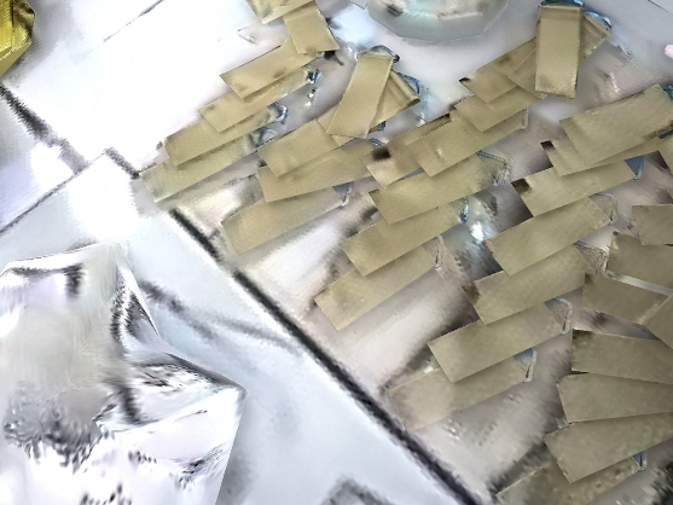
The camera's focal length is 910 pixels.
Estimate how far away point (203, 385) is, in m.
0.721
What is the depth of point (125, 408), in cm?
68.6
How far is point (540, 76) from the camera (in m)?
0.876
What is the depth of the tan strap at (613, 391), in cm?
75.8
